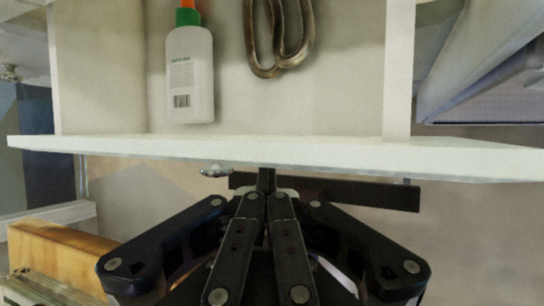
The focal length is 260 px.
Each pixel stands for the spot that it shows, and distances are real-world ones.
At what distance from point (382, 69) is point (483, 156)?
0.142 meters

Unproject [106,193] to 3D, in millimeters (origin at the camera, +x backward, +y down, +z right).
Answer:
(-1595, 249, -1018)

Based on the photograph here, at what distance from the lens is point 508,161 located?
0.086m

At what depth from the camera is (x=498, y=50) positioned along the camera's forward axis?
0.470ft

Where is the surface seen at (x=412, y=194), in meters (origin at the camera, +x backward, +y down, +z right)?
(-0.697, 0.111, 0.378)

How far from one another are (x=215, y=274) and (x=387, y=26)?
12.9 centimetres

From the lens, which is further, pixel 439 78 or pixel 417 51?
pixel 439 78

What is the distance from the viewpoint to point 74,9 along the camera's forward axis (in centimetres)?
25.5

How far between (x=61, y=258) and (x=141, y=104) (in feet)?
0.743

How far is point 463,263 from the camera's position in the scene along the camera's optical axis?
2.688 feet

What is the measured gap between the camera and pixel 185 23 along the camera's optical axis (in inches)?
10.45

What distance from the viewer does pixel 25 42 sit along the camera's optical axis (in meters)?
0.289

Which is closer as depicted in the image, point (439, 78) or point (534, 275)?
point (439, 78)

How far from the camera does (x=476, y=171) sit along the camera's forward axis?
90mm

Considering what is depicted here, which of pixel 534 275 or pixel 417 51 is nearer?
pixel 417 51

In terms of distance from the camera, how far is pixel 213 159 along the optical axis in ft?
0.462
